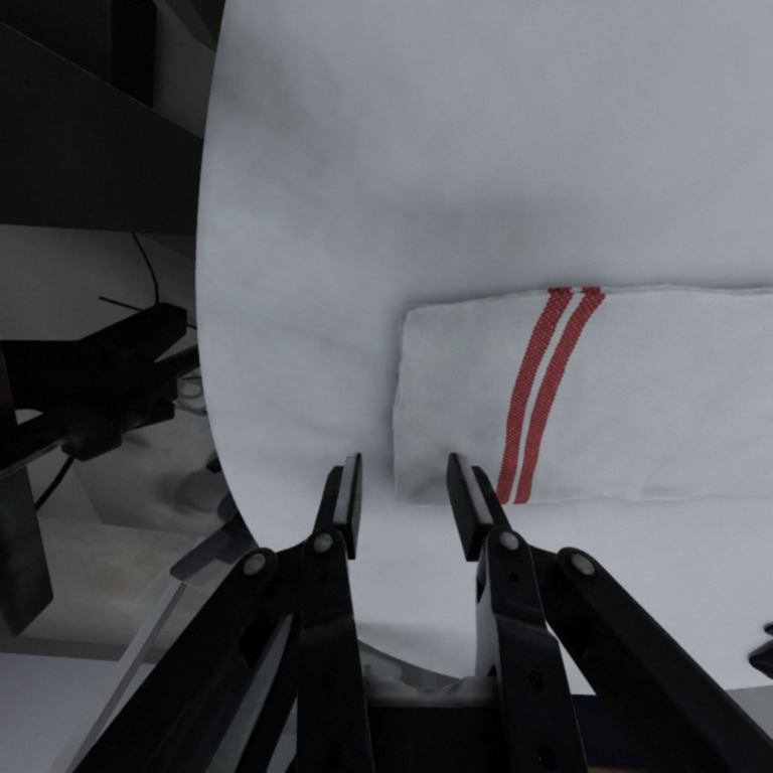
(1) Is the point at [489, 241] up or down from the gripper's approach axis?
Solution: up
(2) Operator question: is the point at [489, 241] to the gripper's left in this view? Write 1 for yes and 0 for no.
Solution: 0
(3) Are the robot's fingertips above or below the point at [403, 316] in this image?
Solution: below
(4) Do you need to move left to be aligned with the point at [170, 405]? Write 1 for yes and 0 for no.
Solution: 1
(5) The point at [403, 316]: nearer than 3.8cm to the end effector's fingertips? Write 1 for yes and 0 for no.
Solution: 0
